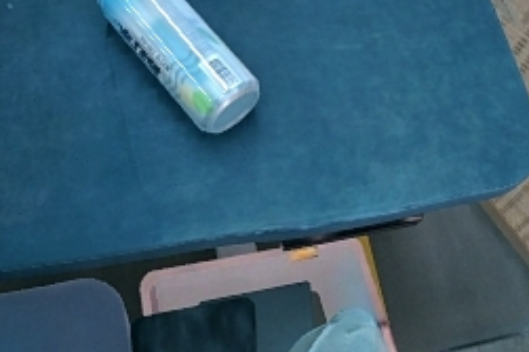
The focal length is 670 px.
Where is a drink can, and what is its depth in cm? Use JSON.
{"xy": [213, 98], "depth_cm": 48.5}
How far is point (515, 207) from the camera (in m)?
1.228
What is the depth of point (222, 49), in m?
0.508
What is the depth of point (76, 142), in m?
0.508
